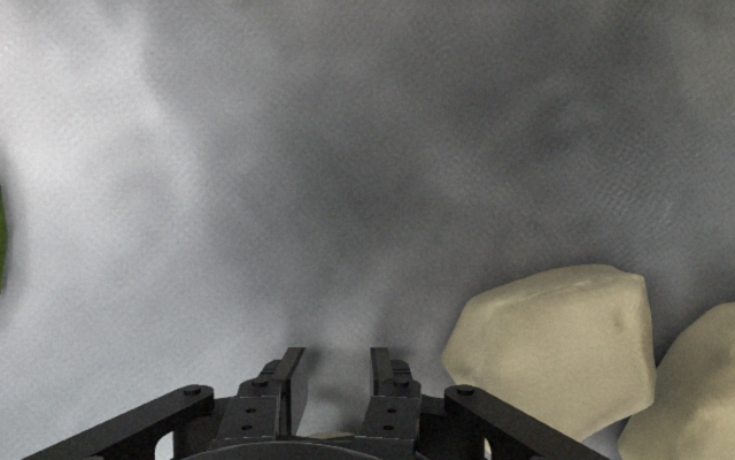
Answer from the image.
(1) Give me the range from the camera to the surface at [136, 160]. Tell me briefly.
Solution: The depth at the surface at [136, 160] is 7.8 in.
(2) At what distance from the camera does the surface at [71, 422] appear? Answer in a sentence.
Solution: From the lens, the surface at [71, 422] is about 8.0 in away.
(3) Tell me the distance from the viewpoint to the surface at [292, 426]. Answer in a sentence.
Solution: Looking through the camera, the surface at [292, 426] is about 6.4 in away.
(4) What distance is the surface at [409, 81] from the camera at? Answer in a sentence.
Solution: The distance from the camera to the surface at [409, 81] comes out to 7.8 in.
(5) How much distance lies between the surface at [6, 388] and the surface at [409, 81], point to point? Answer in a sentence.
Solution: The surface at [6, 388] and the surface at [409, 81] sit about 7.8 in from each other.
